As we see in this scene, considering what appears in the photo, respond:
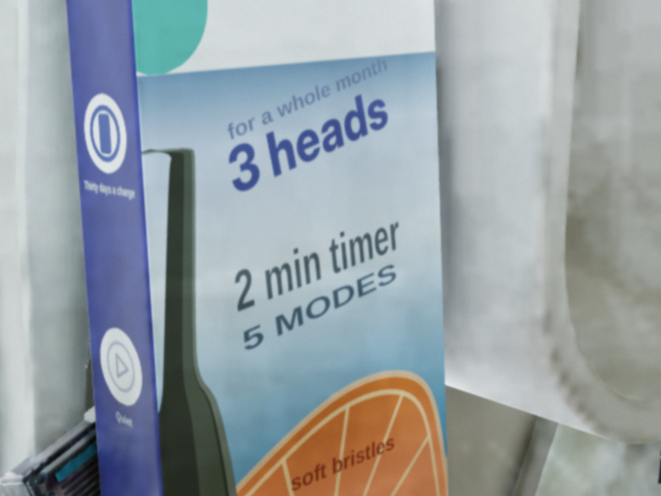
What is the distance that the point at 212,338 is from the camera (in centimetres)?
22.0

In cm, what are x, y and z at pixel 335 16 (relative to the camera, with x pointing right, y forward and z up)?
(0.1, 23.8, 4.6)

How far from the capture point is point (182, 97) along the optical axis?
8.21 inches

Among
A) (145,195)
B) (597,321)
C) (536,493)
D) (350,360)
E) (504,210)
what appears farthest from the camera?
(536,493)

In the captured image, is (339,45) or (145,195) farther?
(339,45)

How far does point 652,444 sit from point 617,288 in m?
0.063

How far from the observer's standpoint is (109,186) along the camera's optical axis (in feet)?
0.697

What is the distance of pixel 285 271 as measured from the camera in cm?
23.3

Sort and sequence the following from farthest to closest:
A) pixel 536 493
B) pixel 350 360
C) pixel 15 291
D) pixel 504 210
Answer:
1. pixel 536 493
2. pixel 504 210
3. pixel 350 360
4. pixel 15 291

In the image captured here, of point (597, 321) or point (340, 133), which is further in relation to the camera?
point (597, 321)

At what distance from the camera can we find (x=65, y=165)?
8.92 inches

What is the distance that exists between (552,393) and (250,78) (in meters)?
0.115

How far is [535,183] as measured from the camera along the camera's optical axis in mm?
265

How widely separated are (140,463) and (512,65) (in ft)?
0.389

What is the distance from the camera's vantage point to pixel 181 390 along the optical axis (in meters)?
0.215

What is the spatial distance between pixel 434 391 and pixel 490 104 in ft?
0.216

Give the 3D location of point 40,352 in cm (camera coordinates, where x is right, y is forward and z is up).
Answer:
(-5.5, 22.8, -2.0)

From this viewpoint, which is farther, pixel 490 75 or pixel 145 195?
pixel 490 75

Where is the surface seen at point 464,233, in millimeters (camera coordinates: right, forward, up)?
(31, 282, 3)

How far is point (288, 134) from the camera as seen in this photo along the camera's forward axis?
23.1 centimetres

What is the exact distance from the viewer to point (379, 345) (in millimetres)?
258

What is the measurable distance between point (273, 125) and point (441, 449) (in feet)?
0.309

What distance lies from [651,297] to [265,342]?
0.546 feet
